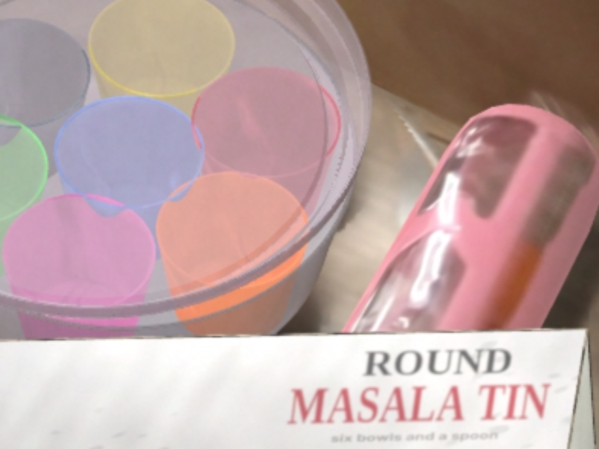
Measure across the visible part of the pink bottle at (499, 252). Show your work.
Real size ≈ 7.7 cm
Endpoints: (415, 204), (560, 287)
Apparent size = √((560 − 415)² + (287 − 204)²) = 167 px
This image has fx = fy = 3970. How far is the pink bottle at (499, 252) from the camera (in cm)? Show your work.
Distance = focal length × real size / apparent size = 3970 × 7.7 / 167 = 183.0 cm
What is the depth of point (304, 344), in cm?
170.6
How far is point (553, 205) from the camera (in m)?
1.838
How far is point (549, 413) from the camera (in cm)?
164.4
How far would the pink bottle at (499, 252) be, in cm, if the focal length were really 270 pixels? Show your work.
Distance = focal length × real size / apparent size = 270 × 7.7 / 167 = 12.4 cm
